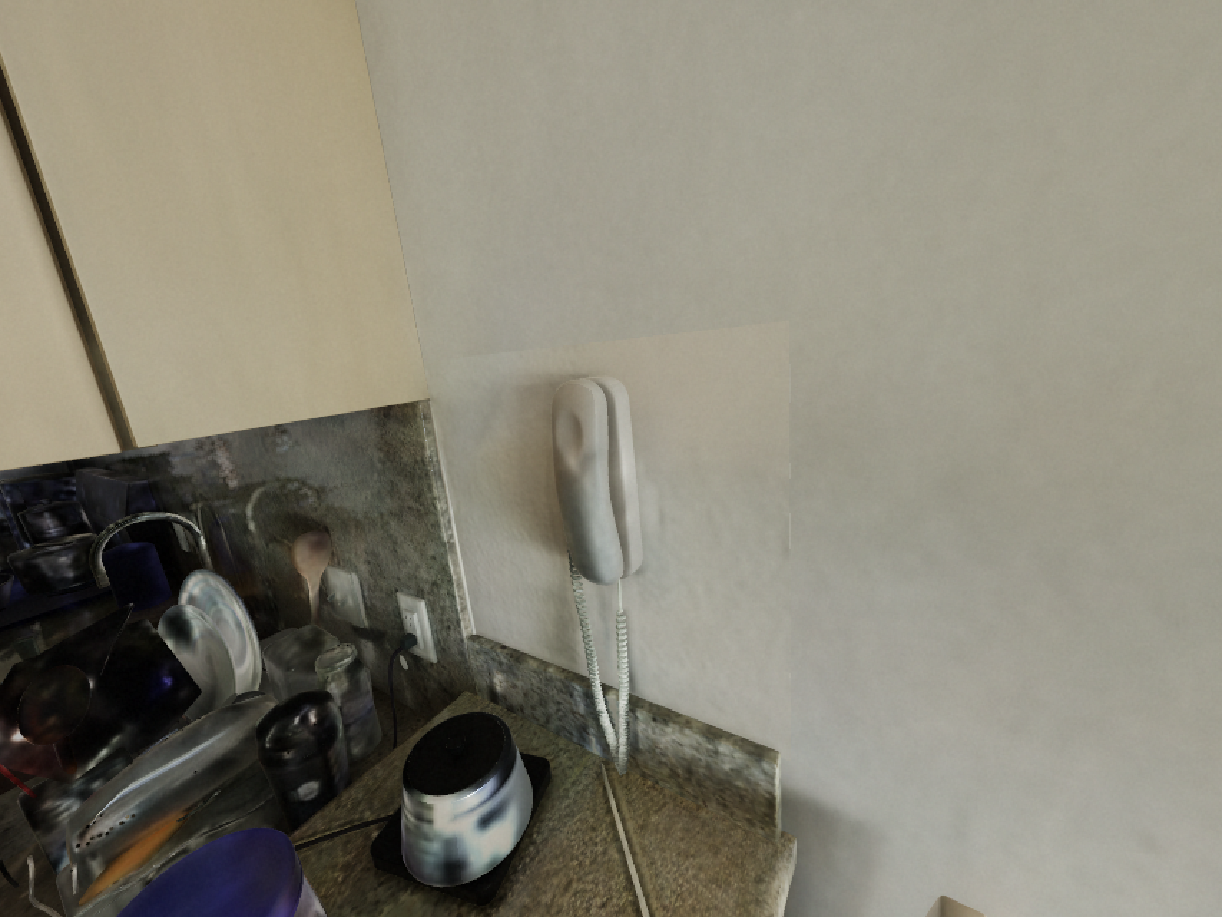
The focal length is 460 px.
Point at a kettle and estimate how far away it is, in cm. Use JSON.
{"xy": [444, 837], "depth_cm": 43.7}
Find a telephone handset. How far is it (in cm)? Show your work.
Pixel: (570, 447)
Endpoints: (574, 380), (595, 583)
Size in the image = √((595 - 574)² + (583 - 380)²) = 204 px
Actual size ≈ 20.6 cm
Depth = focal length · actual size / size in the image = 460 · 20.6 / 204 = 46.5 cm
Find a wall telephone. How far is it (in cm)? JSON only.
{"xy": [625, 490], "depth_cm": 45.4}
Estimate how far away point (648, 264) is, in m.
0.409
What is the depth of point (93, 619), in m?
1.345
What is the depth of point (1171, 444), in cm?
26.3
